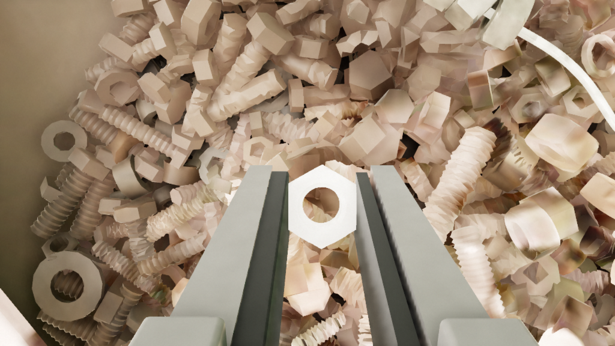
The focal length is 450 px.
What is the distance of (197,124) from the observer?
14.1cm

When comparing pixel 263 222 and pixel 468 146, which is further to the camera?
pixel 468 146

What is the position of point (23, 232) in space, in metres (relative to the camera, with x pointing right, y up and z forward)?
(-0.097, -0.020, 0.153)

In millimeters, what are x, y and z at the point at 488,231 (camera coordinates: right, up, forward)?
(54, -17, 133)

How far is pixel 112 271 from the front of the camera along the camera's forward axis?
0.154 meters

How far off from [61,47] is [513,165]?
0.490 feet

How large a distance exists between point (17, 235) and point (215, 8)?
10.1 centimetres

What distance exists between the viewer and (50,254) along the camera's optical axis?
145mm

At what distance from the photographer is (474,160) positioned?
0.414 ft

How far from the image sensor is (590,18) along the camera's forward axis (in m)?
0.138

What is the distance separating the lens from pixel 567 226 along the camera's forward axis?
0.111 metres

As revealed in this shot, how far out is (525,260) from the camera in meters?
0.131

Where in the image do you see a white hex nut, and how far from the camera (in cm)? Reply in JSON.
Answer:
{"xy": [327, 179], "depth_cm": 7.8}

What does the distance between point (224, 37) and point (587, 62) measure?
0.367 feet

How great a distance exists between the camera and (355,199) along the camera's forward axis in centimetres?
7.8

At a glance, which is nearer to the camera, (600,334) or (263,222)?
(263,222)

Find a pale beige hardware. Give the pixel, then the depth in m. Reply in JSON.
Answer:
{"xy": [255, 101], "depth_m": 0.139}

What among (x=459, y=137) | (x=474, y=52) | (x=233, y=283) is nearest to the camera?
(x=233, y=283)

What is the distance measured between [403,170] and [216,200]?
6.2 centimetres
